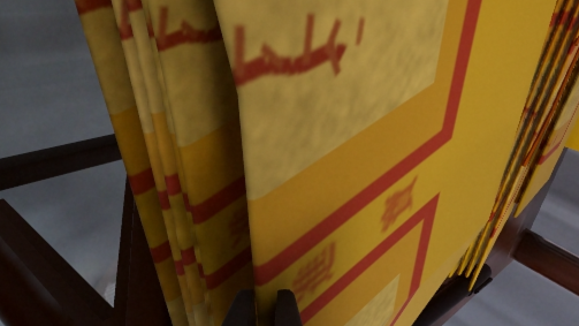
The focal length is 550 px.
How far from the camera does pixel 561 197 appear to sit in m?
0.681

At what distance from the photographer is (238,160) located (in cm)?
13.8

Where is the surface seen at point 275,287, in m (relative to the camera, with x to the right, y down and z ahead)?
(-0.003, 0.027, 0.120)

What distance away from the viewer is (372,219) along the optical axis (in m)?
0.139

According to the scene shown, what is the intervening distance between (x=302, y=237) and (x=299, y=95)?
3.6 centimetres

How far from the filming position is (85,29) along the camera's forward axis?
0.359ft

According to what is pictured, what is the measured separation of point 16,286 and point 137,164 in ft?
0.928

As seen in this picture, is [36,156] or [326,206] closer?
[326,206]

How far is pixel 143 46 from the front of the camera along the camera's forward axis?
0.112 m

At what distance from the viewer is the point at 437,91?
0.132m

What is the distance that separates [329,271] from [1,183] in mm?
449

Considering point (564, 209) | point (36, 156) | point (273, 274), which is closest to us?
point (273, 274)

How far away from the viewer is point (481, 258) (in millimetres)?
324

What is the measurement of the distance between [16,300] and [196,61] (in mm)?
309

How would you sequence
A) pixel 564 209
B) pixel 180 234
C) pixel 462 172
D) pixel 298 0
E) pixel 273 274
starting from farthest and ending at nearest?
pixel 564 209 > pixel 462 172 > pixel 180 234 > pixel 273 274 > pixel 298 0

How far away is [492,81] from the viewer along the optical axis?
0.154 metres

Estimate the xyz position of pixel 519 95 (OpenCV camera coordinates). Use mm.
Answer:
(74, -22, 176)

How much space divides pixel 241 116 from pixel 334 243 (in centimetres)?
5.3

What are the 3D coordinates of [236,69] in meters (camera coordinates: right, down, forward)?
(-0.008, -0.014, 0.083)

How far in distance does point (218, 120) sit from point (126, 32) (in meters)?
0.028

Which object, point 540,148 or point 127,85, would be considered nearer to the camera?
point 127,85

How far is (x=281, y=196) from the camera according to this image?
10.4 centimetres

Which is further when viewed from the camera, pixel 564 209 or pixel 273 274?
pixel 564 209
